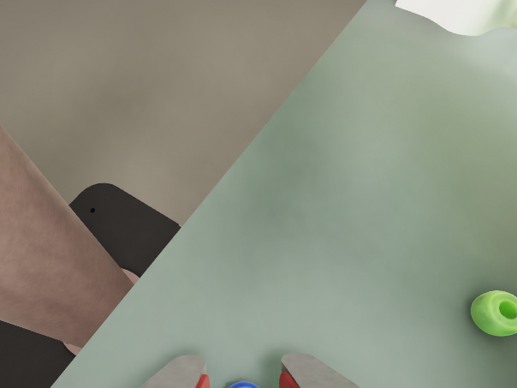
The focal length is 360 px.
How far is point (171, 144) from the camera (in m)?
1.232
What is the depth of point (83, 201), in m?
0.861
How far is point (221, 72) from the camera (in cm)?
137.4
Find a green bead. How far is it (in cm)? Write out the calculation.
Position in the image: (513, 319)
Edge pixels: (499, 291), (499, 335)
Apparent span = 335 - 291 = 44 px
Physical span ≈ 2.8 cm
Distance = focal length · physical span / apparent span = 360 · 2.8 / 44 = 22.9 cm
